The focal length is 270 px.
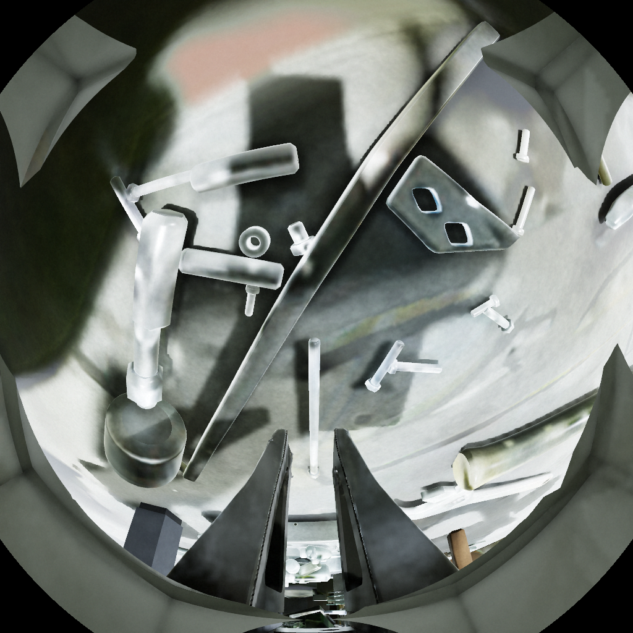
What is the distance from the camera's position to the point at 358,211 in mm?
73

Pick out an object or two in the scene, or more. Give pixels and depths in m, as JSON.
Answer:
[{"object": "long thin rod", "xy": [314, 413], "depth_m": 0.118}, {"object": "adjustable wrench", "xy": [450, 495], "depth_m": 0.170}, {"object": "grey metal bar", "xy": [271, 273], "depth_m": 0.084}, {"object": "flat bar", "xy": [296, 300], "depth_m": 0.085}, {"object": "metal bracket", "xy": [399, 201], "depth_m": 0.076}]

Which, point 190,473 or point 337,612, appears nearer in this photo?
point 190,473

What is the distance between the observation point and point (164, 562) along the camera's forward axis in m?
0.17

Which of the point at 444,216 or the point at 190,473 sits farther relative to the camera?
the point at 190,473

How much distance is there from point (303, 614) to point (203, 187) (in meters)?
1.00

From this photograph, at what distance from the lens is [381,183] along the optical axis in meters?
0.07

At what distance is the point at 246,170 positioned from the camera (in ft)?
0.22

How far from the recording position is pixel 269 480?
63 mm

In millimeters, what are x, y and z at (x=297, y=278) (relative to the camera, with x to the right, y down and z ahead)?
(-6, -12, 82)

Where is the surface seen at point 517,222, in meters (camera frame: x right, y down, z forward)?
(0.080, -0.037, 0.080)

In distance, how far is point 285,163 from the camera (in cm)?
6.7

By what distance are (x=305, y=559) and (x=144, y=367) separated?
408 millimetres

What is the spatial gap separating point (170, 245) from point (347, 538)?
0.11 m

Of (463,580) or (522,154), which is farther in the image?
(522,154)

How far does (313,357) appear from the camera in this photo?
0.10 meters

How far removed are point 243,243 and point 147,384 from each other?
7.0 centimetres

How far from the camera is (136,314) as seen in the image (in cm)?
7.9
